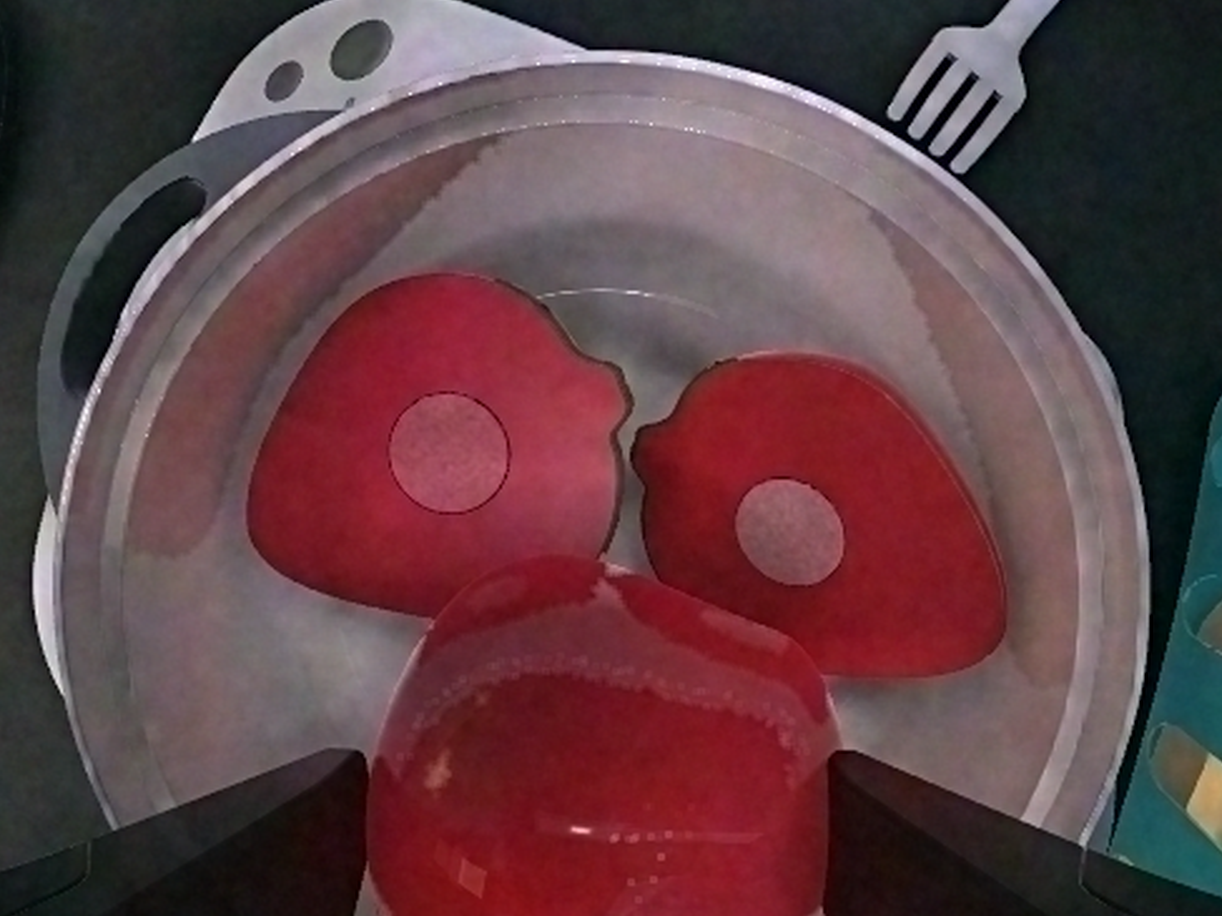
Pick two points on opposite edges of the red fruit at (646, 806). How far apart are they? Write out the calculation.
Actual span: about 4.4 cm
Opposite edges: (371, 772), (827, 829)
Span in the image = sqrt((827 - 371)^2 + (829 - 772)^2) = 460 px
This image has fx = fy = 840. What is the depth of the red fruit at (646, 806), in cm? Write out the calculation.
Distance from the camera = focal length * actual span / span in the image = 840 * 4.4 / 460 = 8.0 cm
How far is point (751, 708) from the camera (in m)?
0.079
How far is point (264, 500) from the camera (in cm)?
10.5
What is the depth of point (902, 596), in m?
0.101
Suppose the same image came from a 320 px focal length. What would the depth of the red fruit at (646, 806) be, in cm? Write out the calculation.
Distance from the camera = focal length * actual span / span in the image = 320 * 4.4 / 460 = 3.1 cm
